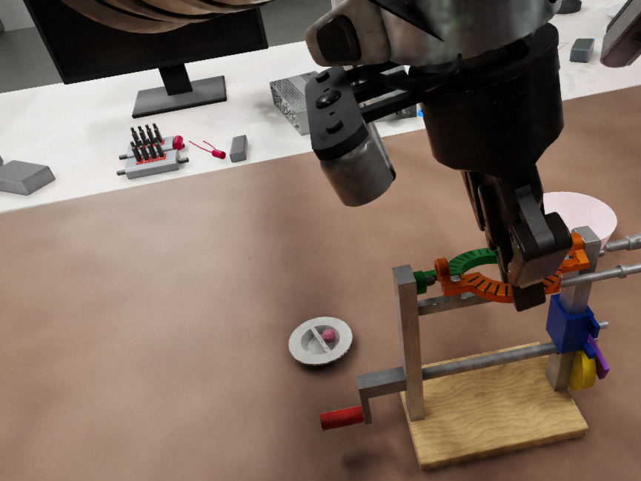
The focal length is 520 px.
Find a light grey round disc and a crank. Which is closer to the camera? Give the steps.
Light grey round disc: at (300, 343), depth ≈ 59.5 cm
Crank: at (396, 379), depth ≈ 45.9 cm
Comparison: 45.9 < 59.5
Answer: crank
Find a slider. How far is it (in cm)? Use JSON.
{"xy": [560, 324], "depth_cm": 44.9}
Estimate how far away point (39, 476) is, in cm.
50.9
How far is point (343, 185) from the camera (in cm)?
23.8
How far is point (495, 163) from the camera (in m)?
0.27
